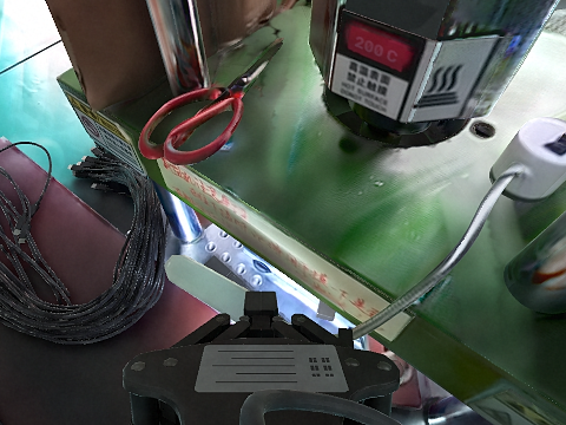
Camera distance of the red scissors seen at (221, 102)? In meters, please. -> 0.269 m
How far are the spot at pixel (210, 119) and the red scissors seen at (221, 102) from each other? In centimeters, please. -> 1.6 cm
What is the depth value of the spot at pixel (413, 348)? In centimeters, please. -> 23.3 cm
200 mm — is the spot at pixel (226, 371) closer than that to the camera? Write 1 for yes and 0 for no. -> 1
